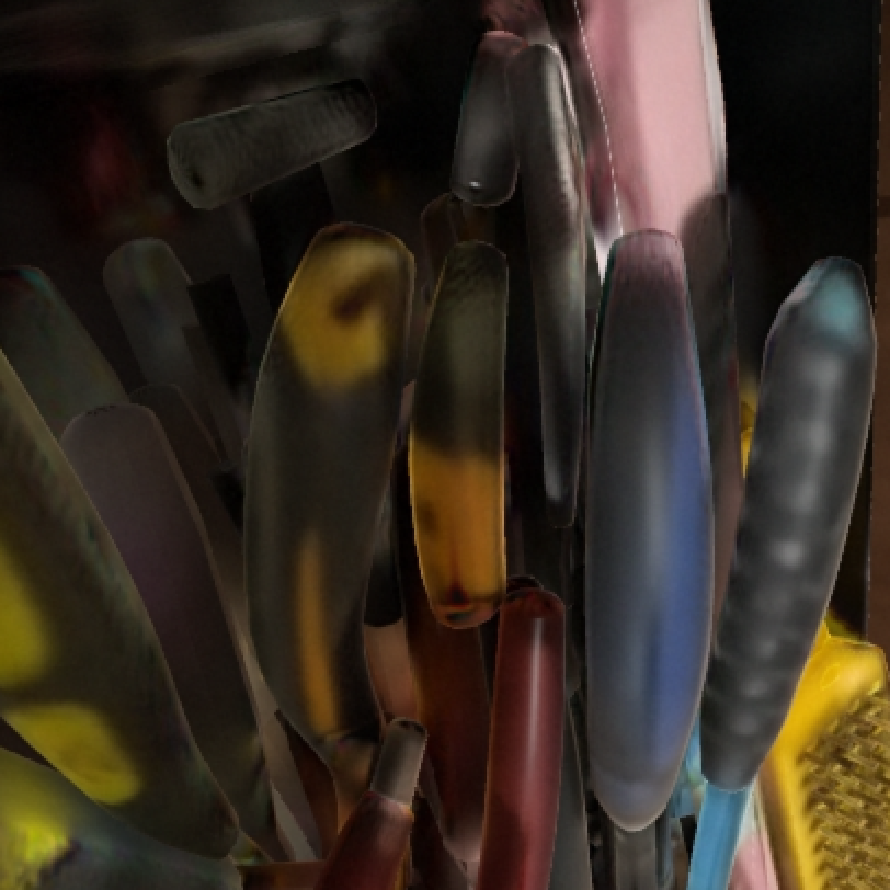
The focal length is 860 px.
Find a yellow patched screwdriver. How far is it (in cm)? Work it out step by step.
Position in the image: (297, 489)
Edge pixels: (308, 742), (339, 223)
Apparent size = sqrt((339 - 308)^2 + (742 - 223)^2) = 520 px
Physical size: about 7.7 cm
Distance from the camera = focal length * physical size / apparent size = 860 * 7.7 / 520 = 12.7 cm
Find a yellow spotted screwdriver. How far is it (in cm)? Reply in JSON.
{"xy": [25, 540], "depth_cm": 8.1}
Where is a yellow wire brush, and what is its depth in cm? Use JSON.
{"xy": [820, 827], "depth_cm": 22.7}
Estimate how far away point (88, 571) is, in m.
0.087
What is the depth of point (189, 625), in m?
0.133
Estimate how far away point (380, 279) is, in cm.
11.5
